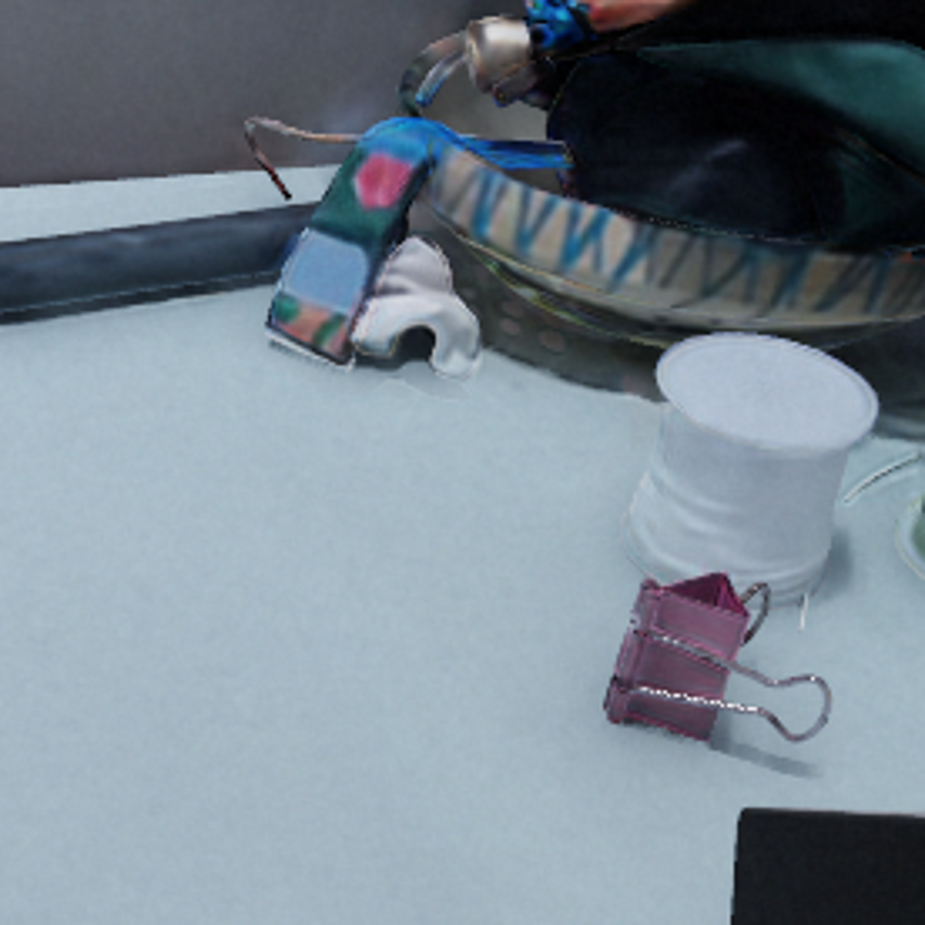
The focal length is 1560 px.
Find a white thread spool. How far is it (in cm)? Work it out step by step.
Location: (749, 410)
Opposite edges: (653, 440), (837, 498)
Size in pixels = sqrt((837 - 653)**2 + (498 - 440)**2) = 193 px
Real size ~ 4.2 cm
Distance = focal length * real size / size in pixels = 1560 * 4.2 / 193 = 33.9 cm
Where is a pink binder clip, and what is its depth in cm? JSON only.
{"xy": [678, 648], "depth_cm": 31.0}
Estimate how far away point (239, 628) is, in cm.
33.7
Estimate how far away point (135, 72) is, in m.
0.506
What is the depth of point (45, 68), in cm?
49.5
